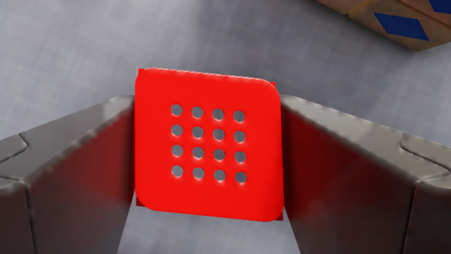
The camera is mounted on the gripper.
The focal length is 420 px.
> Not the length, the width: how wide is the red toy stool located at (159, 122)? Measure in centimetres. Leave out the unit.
2.7
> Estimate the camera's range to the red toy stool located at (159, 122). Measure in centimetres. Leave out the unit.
7.6
